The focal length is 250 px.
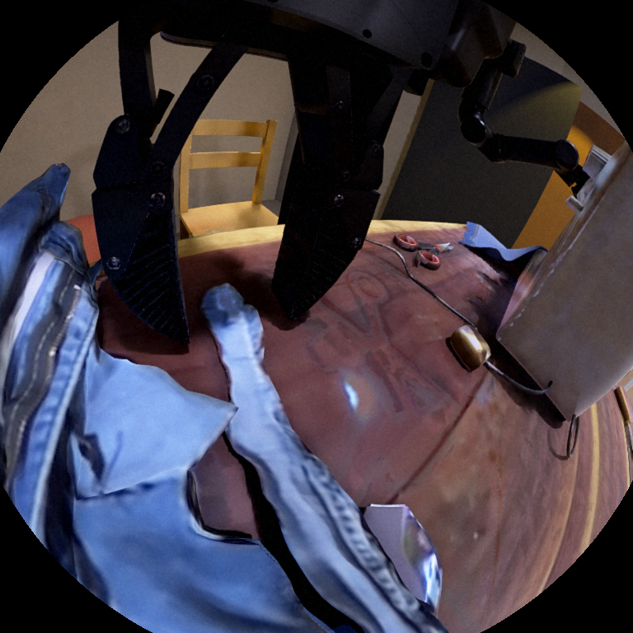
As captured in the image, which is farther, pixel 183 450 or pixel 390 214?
pixel 390 214

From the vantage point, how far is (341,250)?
0.106 metres

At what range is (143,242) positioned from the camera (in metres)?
0.067

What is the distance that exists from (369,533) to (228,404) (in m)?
0.067

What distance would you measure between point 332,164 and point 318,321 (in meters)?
0.091

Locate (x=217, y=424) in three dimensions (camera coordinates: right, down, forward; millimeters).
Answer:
(-33, 36, 72)

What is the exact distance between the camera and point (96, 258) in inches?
22.31

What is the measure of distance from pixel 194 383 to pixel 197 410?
24 millimetres

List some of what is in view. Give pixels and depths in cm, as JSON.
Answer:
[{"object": "long denim strip", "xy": [353, 575], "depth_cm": 3.6}, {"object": "wooden chair", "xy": [191, 220], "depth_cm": 88.5}, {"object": "small brass fitting", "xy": [463, 345], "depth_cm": 14.7}]

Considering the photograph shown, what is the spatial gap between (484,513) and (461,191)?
1.745 meters

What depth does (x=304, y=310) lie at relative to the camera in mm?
124

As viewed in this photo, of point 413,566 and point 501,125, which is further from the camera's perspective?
point 501,125

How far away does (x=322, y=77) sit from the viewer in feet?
0.155

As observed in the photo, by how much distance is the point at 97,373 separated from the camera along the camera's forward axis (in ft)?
0.237

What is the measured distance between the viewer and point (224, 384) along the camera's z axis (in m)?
0.101

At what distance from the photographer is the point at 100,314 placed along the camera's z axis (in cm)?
10.3

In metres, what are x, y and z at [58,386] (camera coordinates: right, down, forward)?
(-0.089, 0.024, 0.049)

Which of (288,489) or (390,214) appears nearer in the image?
(288,489)
